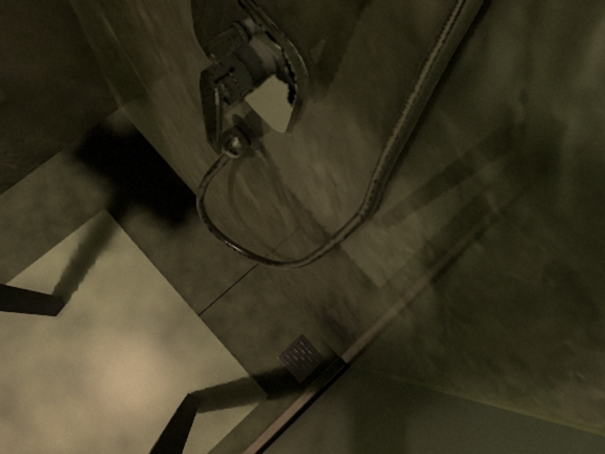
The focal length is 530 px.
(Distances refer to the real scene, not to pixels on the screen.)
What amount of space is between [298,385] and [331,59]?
124.8cm

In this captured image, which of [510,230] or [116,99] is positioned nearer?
[510,230]

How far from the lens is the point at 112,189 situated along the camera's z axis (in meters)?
1.559

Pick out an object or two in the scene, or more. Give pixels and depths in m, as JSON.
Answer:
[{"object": "shower hose wall outlet", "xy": [234, 142], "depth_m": 0.728}]

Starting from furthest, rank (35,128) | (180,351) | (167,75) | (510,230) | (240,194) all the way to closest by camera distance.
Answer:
1. (180,351)
2. (35,128)
3. (240,194)
4. (167,75)
5. (510,230)

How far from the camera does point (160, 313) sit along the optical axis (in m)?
1.495

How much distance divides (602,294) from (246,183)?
2.266 ft

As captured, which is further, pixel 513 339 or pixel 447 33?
pixel 513 339

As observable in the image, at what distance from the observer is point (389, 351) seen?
99.2 centimetres

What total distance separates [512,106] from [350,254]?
0.471 meters

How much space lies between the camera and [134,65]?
3.355ft

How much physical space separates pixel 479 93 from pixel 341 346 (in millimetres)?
1137

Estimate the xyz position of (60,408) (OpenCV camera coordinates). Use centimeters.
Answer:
(-65.0, 48.7, 141.1)

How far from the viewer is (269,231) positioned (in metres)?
1.103

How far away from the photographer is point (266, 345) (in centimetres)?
153.4

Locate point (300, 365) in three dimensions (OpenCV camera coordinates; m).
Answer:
(-0.005, 0.403, 1.536)

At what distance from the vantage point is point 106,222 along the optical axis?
152.4 centimetres

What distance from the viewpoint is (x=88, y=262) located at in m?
1.495
